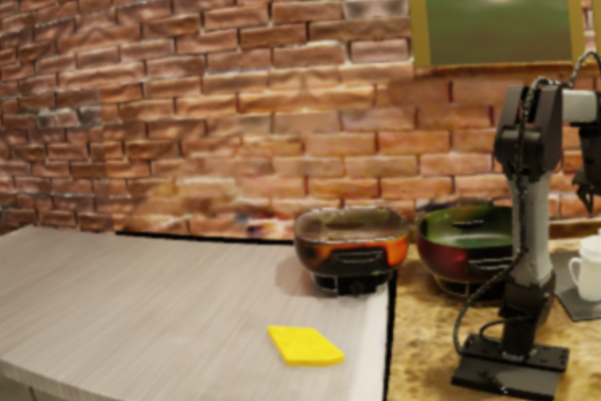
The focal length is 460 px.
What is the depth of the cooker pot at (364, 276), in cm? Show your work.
True size ≈ 25.5 cm
Edge pixels: (299, 261), (402, 264)
Size in the image = √((402 − 299)² + (264 − 261)²) = 103 px
Depth = focal length × true size / size in the image = 460 × 25.5 / 103 = 113.9 cm
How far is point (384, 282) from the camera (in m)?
1.088
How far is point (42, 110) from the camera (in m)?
1.754
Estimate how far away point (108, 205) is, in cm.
169.5
